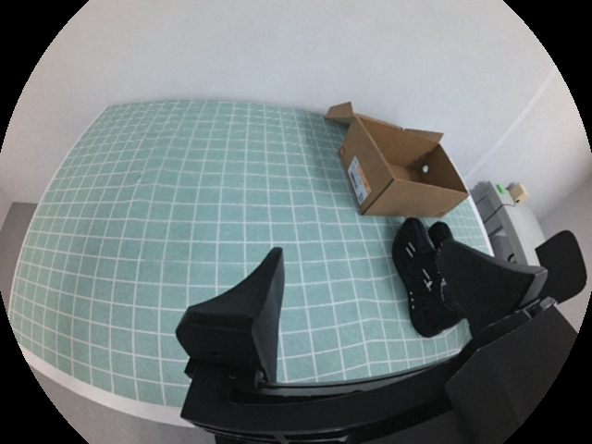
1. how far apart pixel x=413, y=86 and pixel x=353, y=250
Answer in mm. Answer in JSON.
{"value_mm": 645}
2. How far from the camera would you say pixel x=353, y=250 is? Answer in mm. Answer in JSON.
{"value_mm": 401}
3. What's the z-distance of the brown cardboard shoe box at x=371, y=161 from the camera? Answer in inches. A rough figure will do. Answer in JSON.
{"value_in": 16}
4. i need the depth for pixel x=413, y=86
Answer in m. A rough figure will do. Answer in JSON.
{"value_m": 0.56}
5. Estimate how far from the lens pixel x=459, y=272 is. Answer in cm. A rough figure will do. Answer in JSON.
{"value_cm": 9}
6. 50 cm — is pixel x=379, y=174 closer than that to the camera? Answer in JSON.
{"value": true}
